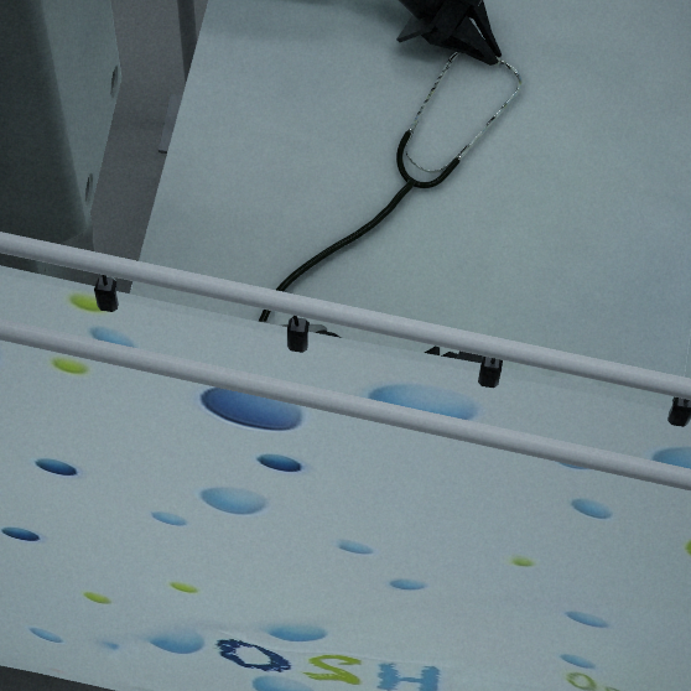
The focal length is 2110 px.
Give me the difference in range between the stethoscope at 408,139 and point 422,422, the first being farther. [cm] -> About 117cm further away.
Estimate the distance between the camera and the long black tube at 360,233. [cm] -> Depth: 226cm.
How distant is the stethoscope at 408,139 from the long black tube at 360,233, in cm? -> Somewhere around 13cm.
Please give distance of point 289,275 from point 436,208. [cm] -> It's about 18cm.
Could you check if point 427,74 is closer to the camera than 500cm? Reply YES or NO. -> YES
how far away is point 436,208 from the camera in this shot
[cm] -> 229cm, roughly.
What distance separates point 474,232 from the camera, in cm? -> Roughly 228cm.
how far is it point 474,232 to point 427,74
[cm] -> Just about 20cm.
